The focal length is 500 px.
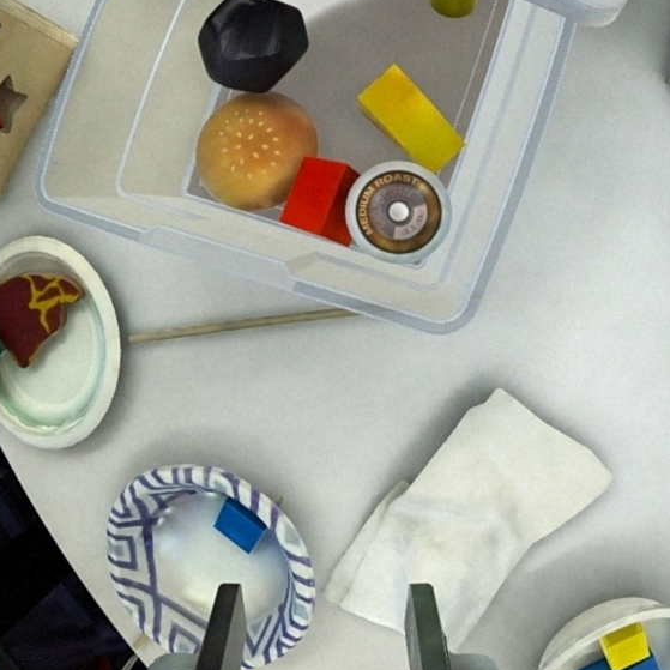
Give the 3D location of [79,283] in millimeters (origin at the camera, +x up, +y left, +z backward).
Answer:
(38, 172, -311)

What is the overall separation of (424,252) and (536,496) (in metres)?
0.157

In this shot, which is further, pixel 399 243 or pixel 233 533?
pixel 233 533

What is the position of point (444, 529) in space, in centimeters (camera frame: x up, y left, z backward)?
(-12.0, -6.8, -29.2)

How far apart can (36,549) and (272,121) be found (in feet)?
1.560

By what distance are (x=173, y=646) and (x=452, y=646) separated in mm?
191

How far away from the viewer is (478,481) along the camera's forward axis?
276 millimetres

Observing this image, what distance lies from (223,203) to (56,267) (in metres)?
0.132

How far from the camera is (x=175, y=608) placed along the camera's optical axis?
0.313 meters

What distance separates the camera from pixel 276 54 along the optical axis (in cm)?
23.8

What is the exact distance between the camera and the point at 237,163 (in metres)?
0.270

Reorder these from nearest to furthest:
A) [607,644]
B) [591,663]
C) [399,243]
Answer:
[399,243]
[607,644]
[591,663]

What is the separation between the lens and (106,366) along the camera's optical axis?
0.301 metres

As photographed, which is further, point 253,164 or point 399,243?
point 253,164

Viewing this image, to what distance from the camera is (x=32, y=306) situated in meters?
0.308

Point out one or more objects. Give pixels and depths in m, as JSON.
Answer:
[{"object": "yellow wedge block", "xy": [410, 119], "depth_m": 0.260}]

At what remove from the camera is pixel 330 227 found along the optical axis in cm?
25.7

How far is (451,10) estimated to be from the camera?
0.830ft
